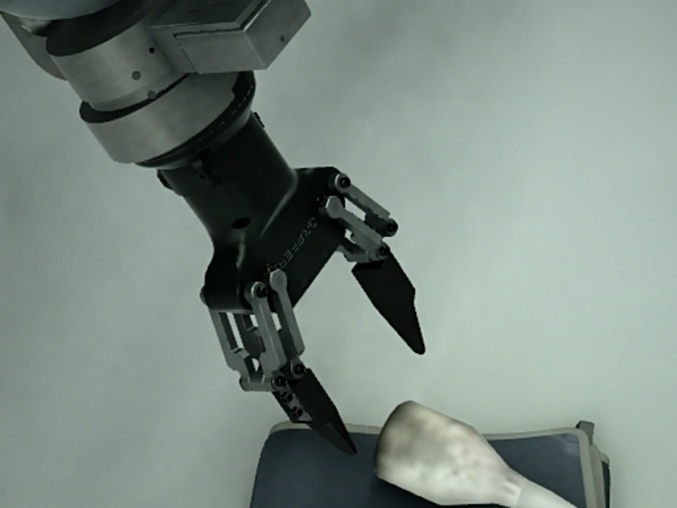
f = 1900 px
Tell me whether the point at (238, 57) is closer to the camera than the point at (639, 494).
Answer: Yes
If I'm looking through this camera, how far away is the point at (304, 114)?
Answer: 47.5 in
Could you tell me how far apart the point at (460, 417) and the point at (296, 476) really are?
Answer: 4.2 in
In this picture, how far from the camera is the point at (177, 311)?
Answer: 43.6 in
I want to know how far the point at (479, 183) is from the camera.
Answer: 45.5 in
